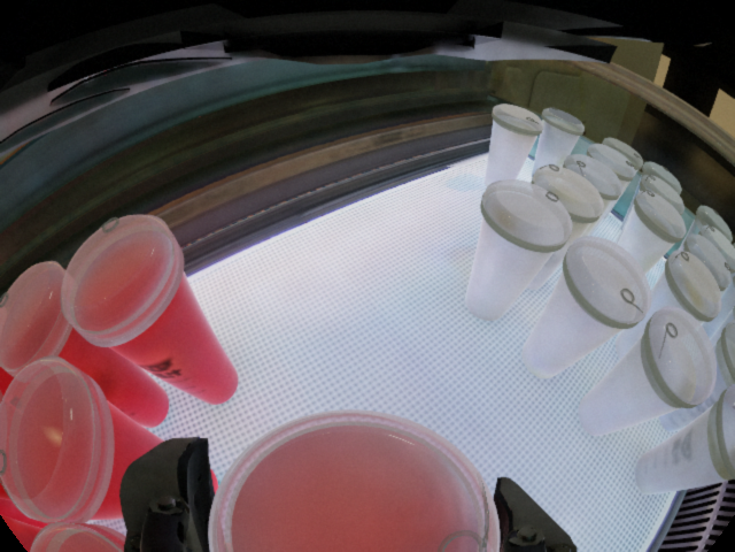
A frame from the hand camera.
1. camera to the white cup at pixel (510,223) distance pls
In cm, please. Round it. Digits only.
22
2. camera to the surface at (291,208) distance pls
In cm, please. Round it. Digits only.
43
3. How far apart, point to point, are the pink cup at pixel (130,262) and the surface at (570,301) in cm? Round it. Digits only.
30
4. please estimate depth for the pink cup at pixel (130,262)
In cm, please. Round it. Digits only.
13
